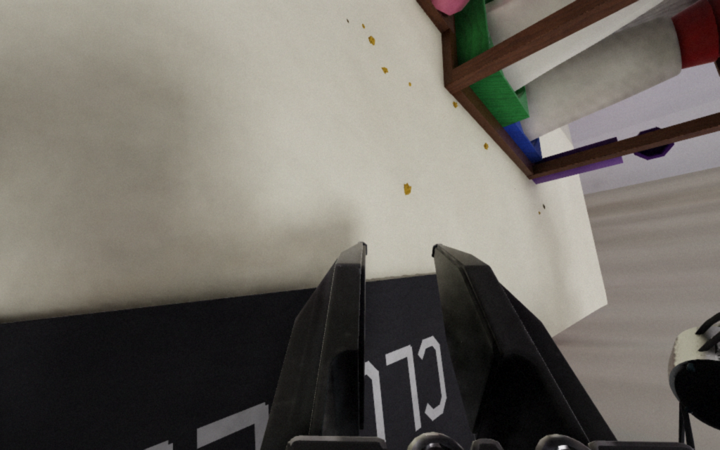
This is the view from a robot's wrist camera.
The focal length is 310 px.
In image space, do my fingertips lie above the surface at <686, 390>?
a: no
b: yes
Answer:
b
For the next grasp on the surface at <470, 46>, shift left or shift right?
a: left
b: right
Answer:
b
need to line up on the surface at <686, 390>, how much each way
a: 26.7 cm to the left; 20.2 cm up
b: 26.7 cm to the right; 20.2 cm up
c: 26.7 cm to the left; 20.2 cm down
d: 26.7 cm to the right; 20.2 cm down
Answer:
d
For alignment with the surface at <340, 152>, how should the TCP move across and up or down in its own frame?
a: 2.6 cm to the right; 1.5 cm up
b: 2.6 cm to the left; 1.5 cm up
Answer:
b
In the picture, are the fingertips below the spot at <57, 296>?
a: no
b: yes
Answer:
a
